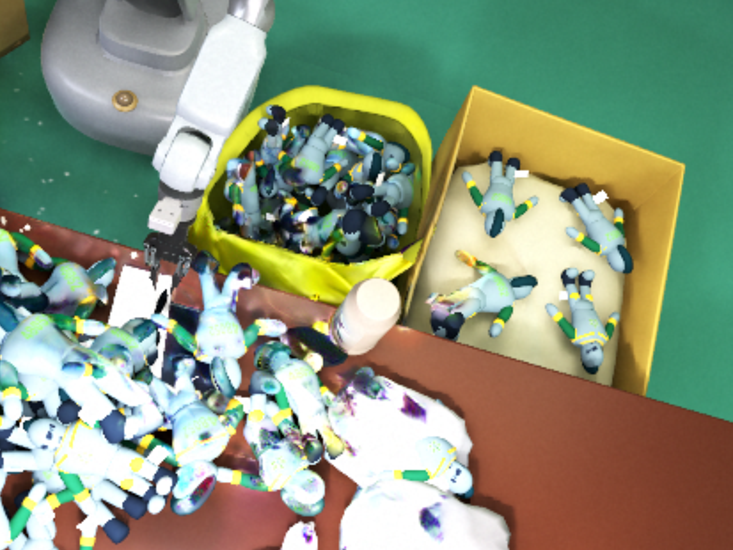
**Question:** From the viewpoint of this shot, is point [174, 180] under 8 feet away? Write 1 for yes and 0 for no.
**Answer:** 1

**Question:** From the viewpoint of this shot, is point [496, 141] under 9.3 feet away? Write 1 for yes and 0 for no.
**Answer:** 1

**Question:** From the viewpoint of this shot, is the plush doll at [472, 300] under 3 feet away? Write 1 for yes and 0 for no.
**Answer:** 0

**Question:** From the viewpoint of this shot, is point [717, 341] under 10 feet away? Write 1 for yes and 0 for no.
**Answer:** 1

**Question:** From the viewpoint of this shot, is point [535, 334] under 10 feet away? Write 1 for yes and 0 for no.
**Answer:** 1

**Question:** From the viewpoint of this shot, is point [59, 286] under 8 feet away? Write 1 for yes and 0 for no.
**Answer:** 1

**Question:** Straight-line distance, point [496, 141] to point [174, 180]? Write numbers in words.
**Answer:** Three feet.

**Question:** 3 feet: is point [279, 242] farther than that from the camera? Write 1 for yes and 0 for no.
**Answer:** 1

